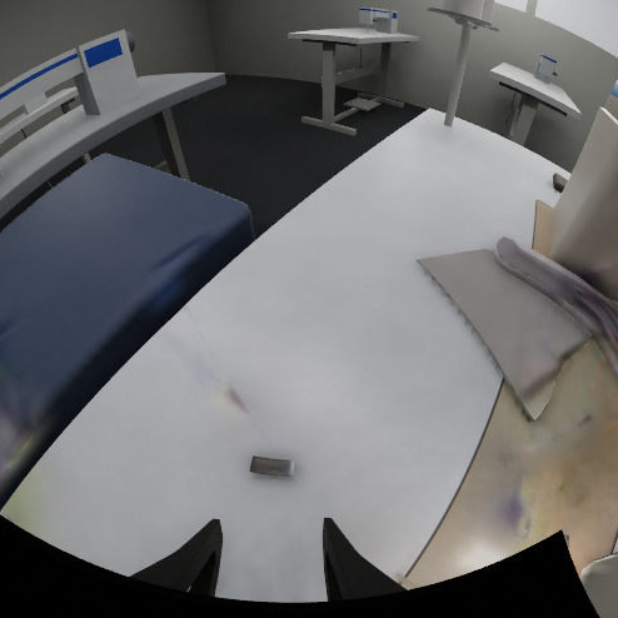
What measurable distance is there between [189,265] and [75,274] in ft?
0.497

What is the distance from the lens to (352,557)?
0.076 metres

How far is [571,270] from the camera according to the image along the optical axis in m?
0.241

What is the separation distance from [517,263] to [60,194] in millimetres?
695

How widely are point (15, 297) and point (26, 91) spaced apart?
59.5cm

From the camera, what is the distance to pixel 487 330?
21.6 centimetres

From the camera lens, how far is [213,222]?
1.124ft

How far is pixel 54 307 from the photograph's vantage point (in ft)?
0.887

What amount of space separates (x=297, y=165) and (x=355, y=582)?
1897mm

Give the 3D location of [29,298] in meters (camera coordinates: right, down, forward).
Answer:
(-0.347, -0.014, 0.275)

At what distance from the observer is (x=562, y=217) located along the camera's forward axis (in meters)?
0.265

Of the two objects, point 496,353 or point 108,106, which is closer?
point 496,353

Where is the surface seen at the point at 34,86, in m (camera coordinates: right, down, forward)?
(-0.651, -0.544, 0.395)

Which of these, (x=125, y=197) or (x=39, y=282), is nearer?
(x=39, y=282)

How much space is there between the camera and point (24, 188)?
0.430m

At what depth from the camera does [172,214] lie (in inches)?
13.94

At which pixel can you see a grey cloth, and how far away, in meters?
[514, 318], 0.223 meters

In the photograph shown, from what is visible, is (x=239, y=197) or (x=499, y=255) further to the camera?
(x=239, y=197)
